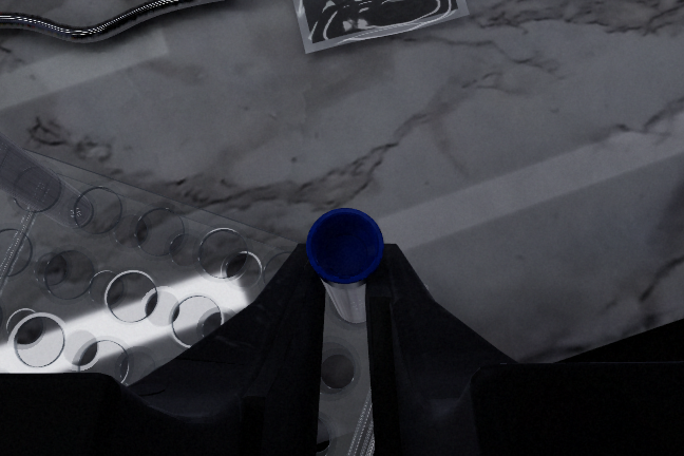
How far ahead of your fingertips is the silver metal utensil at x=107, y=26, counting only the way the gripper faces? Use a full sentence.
The fingertips would draw level with the silver metal utensil at x=107, y=26 after a forward move of 11.1 cm.
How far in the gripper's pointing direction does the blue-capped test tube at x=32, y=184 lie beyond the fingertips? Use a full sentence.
To be level with the blue-capped test tube at x=32, y=184, the gripper must still advance 3.6 cm.
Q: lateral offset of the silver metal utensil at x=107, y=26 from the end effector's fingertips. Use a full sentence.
The side-to-side move that centers the gripper on the silver metal utensil at x=107, y=26 is 8.1 cm left.
